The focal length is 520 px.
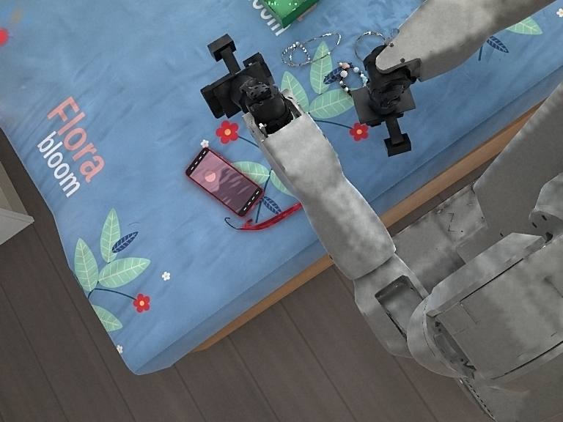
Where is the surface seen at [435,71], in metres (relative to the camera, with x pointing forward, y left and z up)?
(0.822, -0.243, 0.220)

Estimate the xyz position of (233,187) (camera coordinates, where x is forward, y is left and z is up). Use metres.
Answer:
(1.072, 0.099, 0.047)

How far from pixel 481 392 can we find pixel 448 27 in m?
0.774

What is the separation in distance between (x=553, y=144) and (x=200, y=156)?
0.736m

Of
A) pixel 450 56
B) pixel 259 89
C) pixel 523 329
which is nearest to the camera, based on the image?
pixel 523 329

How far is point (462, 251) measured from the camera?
117.5 cm

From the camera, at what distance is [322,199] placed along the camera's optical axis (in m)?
0.845

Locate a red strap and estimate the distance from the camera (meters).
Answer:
(255, 227), 1.059 meters

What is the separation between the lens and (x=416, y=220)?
131.5cm

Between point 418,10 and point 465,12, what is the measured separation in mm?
68

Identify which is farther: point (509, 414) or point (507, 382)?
point (509, 414)

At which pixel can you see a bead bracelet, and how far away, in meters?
[364,80], 1.067 meters

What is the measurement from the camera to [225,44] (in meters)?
0.913

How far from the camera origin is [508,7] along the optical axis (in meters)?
0.761

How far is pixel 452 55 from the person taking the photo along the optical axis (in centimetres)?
78.3

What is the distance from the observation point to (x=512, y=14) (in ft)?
2.524

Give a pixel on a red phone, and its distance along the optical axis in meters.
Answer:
[215, 176], 1.081 meters

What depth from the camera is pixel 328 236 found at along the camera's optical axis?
853mm

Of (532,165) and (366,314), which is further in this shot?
(366,314)

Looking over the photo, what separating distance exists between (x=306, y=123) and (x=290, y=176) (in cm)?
9.2
